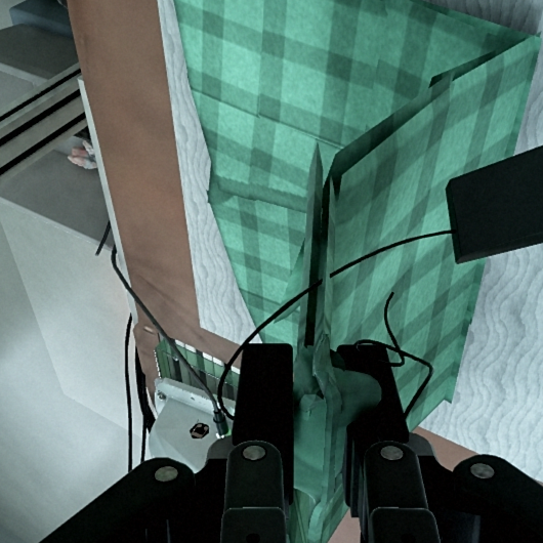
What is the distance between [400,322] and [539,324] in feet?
0.411

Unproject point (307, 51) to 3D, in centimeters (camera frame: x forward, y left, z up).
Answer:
(36.9, -1.9, 11.6)

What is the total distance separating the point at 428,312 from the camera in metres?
0.355

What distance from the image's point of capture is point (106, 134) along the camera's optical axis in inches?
25.72

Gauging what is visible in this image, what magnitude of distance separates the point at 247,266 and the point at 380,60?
211 mm

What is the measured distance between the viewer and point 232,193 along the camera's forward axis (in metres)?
0.470

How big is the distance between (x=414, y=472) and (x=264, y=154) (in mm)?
310

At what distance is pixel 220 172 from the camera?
0.463 m

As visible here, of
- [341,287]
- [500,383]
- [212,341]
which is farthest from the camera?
[212,341]

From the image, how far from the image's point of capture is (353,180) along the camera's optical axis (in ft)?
0.693

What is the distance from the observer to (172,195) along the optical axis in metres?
0.658

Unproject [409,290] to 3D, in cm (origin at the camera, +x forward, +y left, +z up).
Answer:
(32.3, -6.4, -0.9)

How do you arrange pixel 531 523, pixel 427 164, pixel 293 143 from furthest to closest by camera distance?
pixel 293 143 → pixel 427 164 → pixel 531 523

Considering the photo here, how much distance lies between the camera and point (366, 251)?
9.78 inches

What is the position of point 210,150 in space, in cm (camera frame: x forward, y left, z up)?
(45.5, 4.0, 7.9)

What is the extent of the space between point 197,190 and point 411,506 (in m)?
0.388

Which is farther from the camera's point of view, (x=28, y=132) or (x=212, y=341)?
(x=28, y=132)

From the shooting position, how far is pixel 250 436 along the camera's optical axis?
16.5 cm

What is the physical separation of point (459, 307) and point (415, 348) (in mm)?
41

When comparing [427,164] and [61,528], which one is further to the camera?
[427,164]

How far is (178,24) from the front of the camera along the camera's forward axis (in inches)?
15.88

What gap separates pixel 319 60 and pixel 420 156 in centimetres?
13.8

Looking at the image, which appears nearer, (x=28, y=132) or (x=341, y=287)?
(x=341, y=287)
